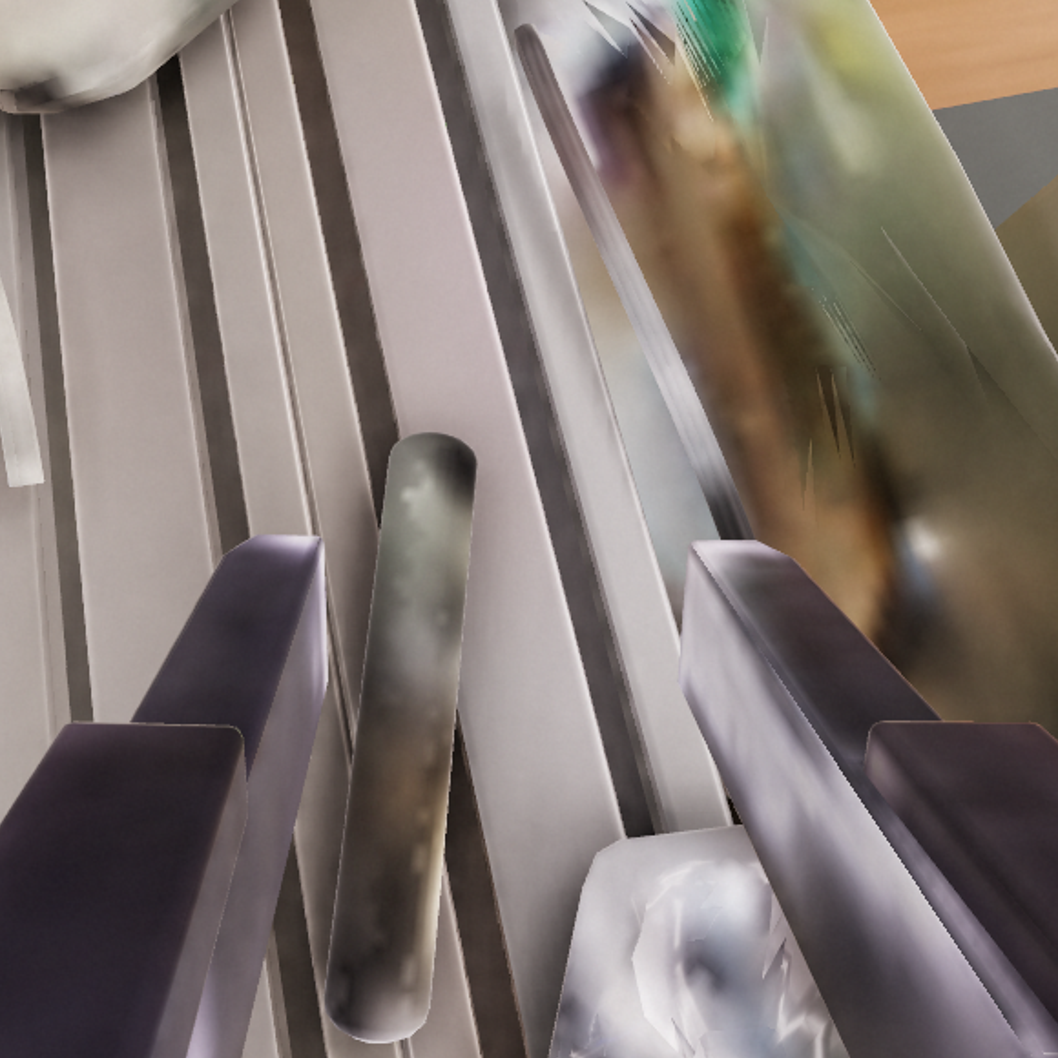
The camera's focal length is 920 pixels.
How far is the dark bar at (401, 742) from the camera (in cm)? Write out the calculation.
True size ≈ 8.8 cm
Endpoints: (372, 1043), (433, 432)
Size in the image = √((433 - 372)² + (1043 - 432)²) = 614 px
Distance from the camera = focal length · true size / size in the image = 920 · 8.8 / 614 = 13.2 cm
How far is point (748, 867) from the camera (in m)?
0.132
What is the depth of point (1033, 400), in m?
0.282
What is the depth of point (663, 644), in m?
0.159
